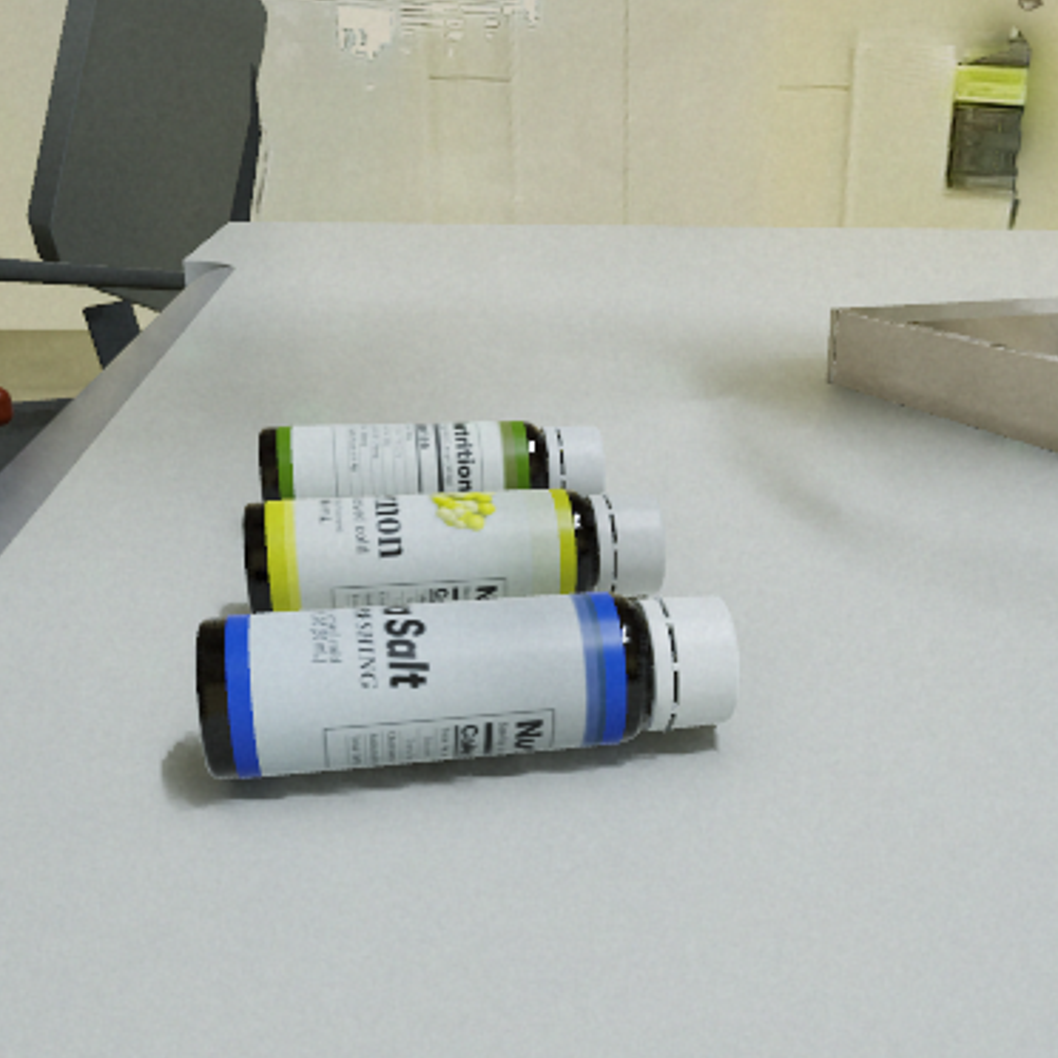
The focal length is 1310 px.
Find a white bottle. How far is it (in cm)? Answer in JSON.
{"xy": [584, 692], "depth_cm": 19.1}
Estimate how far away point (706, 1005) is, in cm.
14.7
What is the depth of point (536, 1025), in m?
0.143
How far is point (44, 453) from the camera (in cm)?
38.1
